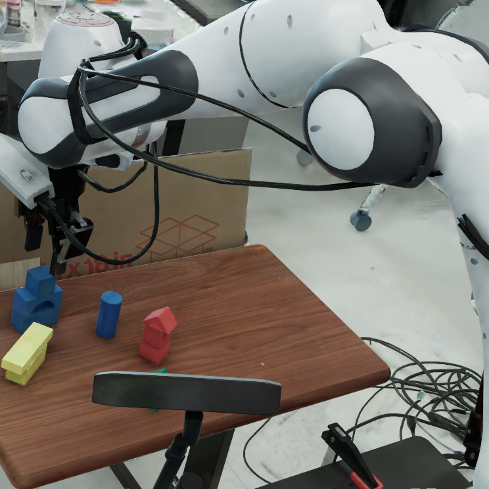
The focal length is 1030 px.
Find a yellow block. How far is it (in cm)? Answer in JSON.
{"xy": [19, 351], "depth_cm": 131.3}
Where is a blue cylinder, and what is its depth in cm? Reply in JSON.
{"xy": [107, 326], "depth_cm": 142.7}
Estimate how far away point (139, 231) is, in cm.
161.1
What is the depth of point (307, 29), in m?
0.907
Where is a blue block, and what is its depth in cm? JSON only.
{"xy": [25, 304], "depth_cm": 138.3}
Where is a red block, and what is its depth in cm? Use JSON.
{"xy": [159, 321], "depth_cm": 137.4}
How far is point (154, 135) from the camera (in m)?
1.186
